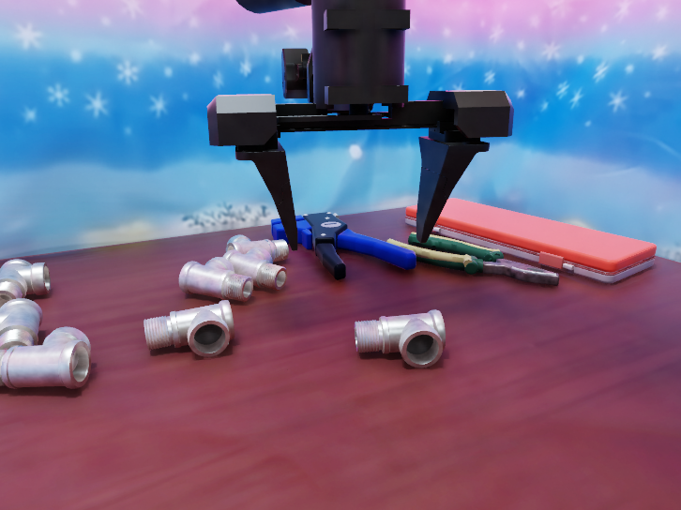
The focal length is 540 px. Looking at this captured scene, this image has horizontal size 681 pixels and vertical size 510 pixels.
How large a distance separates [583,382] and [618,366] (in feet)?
0.114

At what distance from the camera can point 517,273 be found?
0.459 meters

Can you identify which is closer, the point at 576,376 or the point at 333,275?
the point at 576,376

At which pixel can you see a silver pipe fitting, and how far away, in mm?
(424, 329), 314 mm

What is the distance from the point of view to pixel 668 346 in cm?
35.2

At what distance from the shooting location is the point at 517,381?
309mm

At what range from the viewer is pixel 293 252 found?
1.747 feet

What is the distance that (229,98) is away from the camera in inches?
12.11

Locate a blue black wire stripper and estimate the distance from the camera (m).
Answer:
(332,232), 0.529 m

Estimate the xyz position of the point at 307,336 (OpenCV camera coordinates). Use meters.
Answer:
(-0.022, 0.054, 0.360)

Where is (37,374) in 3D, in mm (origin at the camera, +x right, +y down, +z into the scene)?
(-161, 63, 285)

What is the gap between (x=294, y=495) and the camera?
22.3cm

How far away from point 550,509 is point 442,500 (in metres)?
0.042

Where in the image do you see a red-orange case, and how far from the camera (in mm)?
(522, 232), 531 mm

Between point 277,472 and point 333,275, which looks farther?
point 333,275

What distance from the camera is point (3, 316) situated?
33.1cm

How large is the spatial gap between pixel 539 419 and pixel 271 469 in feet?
0.447

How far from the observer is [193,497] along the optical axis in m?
0.221

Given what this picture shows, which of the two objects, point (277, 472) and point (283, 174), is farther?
point (283, 174)

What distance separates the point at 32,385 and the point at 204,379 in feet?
0.297
